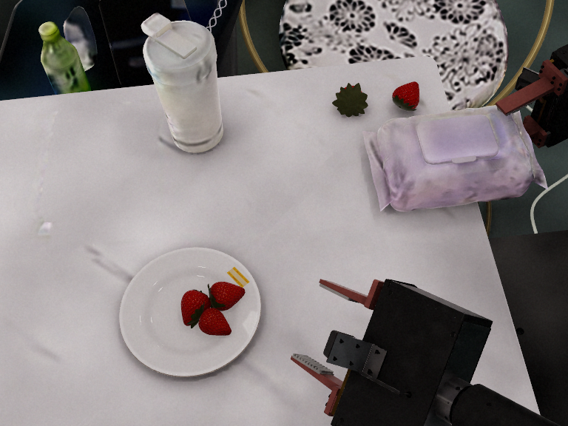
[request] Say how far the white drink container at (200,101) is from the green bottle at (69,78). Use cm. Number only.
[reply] 52.9
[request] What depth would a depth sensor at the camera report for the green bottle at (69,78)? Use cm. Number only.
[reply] 135.6
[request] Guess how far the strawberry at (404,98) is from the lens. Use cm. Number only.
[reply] 99.4
